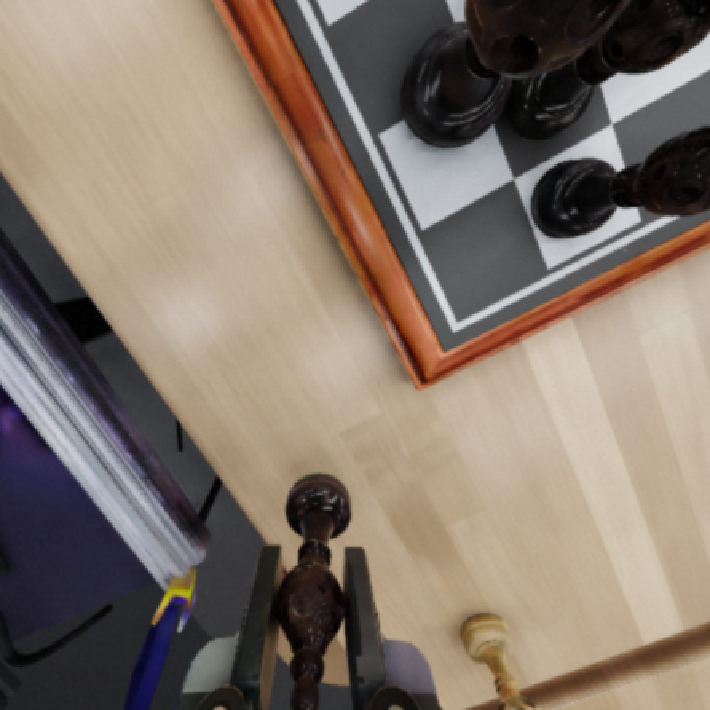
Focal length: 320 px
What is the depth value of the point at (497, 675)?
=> 217 mm.
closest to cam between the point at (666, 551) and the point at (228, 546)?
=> The point at (666, 551).
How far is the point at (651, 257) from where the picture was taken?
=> 145 mm.
